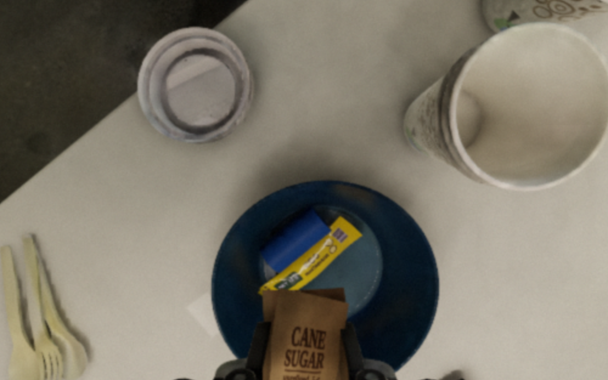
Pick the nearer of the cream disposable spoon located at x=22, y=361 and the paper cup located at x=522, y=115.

paper cup

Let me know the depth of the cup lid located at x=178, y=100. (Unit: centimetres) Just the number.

29.5

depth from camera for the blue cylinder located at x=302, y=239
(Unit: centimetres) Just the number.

29.6

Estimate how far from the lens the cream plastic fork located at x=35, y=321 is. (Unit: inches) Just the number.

12.6

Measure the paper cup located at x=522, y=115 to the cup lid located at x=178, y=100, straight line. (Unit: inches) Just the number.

10.6

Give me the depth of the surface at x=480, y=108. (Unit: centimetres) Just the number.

29.0

